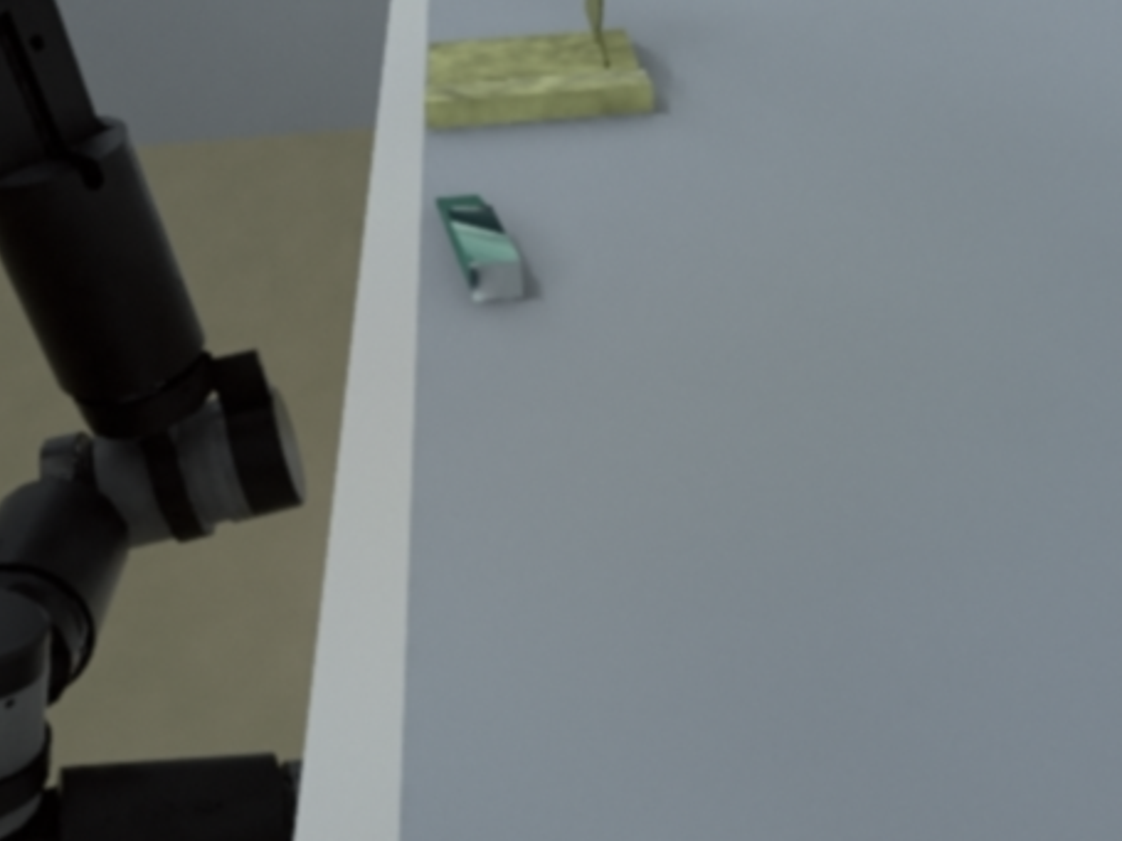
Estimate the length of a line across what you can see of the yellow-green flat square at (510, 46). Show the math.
True size ≈ 11.9 cm
Opposite edges: (429, 53), (628, 38)
Apparent size = √((628 - 429)² + (53 - 38)²) = 200 px
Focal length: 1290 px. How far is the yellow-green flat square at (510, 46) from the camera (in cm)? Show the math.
Distance from the camera = focal length × true size / apparent size = 1290 × 11.9 / 200 = 76.8 cm
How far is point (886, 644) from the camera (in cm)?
35.4
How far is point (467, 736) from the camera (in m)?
0.334
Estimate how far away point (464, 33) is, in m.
0.811
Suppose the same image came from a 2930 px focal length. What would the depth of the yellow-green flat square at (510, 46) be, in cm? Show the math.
Distance from the camera = focal length × true size / apparent size = 2930 × 11.9 / 200 = 174.3 cm
